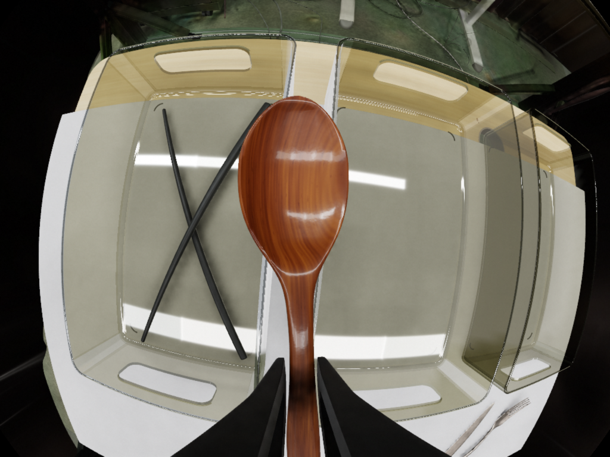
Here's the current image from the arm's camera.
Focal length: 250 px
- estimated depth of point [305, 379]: 4 inches.
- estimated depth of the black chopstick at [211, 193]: 7 inches.
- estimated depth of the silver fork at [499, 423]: 8 inches.
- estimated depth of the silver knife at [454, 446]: 8 inches.
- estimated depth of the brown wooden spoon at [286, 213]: 4 inches.
